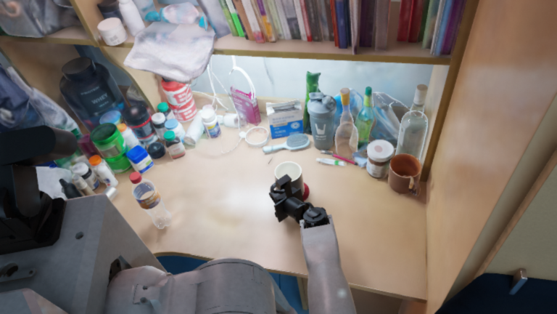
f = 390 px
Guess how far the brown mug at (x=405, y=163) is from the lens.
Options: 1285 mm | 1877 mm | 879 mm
1285 mm
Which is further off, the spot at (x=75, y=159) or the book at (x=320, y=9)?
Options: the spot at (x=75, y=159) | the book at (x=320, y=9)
the spot at (x=75, y=159)
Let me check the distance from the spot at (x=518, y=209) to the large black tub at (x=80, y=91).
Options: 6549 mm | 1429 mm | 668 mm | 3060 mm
1429 mm
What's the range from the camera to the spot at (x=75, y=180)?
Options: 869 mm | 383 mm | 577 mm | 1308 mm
1308 mm
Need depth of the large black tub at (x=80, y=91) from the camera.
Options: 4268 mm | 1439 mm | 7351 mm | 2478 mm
1439 mm
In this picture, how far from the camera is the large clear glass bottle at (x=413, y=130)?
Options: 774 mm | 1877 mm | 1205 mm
1205 mm
